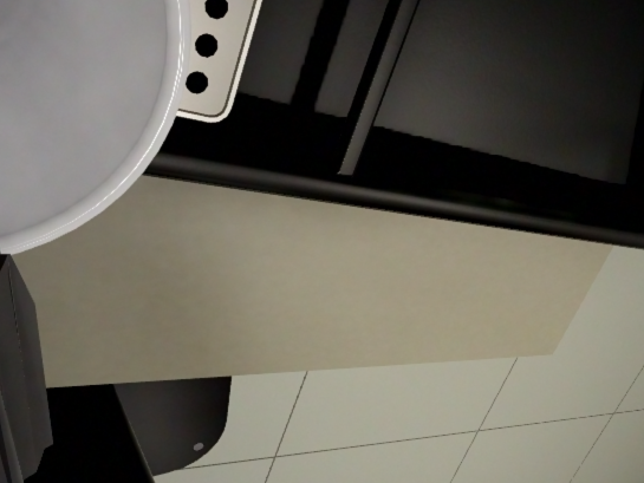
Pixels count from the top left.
does the tool need to go right to center on the spot at (x=481, y=252)
Yes or no?
Answer:
Yes.
Depth estimate for the spot at (x=343, y=91), please.
Answer:
226 mm.
how far ahead along the gripper direction is the spot at (x=104, y=200)
Answer:
33 mm.
What is the depth gap between the gripper fingertips and the spot at (x=481, y=252), along the approach direction only?
Answer:
221 mm.
How far above or below the gripper's pointing line does the spot at (x=104, y=200) sit in the in-hand camera?
Answer:
Up: 9 mm.
Should you shift left or right to be lined up with the spot at (x=104, y=200)?
Answer:
Left.
